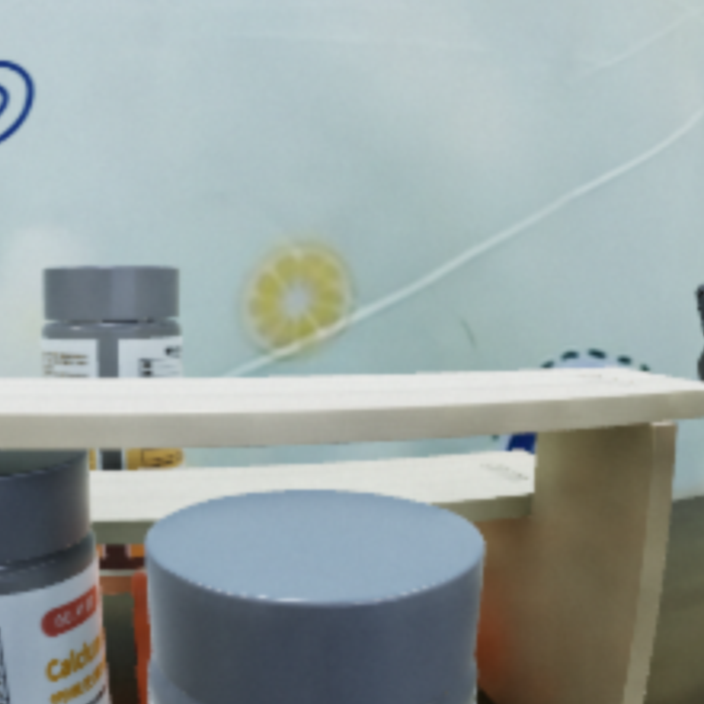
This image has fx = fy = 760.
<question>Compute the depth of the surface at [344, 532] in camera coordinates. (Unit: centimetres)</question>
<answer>11.4 centimetres</answer>
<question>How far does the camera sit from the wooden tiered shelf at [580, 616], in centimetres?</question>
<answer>19.7 centimetres</answer>
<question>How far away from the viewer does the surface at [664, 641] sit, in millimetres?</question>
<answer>286 millimetres</answer>
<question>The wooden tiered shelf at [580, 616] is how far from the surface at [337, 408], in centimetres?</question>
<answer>10.3 centimetres</answer>
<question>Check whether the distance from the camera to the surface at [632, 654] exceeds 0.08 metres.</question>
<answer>yes</answer>
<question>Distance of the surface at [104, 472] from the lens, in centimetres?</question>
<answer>24.3 centimetres</answer>
